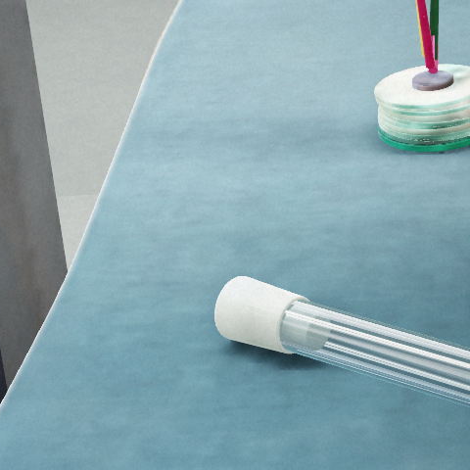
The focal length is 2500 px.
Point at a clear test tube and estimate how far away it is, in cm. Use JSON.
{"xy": [303, 322], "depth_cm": 68.6}
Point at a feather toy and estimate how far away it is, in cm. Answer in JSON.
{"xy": [418, 116], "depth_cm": 81.3}
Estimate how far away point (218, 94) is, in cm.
88.7
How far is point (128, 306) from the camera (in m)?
0.741
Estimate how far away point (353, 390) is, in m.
0.678
